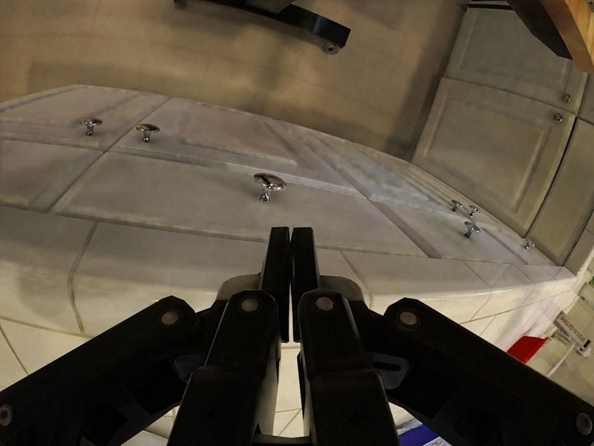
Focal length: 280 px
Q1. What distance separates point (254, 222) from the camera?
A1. about 210mm

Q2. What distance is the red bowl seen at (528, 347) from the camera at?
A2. about 396mm

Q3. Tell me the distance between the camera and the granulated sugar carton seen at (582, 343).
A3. about 489mm

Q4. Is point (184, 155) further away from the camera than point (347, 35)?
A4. no

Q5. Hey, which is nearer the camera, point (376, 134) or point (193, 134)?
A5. point (193, 134)

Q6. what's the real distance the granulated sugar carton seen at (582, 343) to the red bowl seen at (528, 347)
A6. about 444mm

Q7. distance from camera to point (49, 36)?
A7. about 537mm

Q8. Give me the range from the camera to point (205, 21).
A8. about 721mm

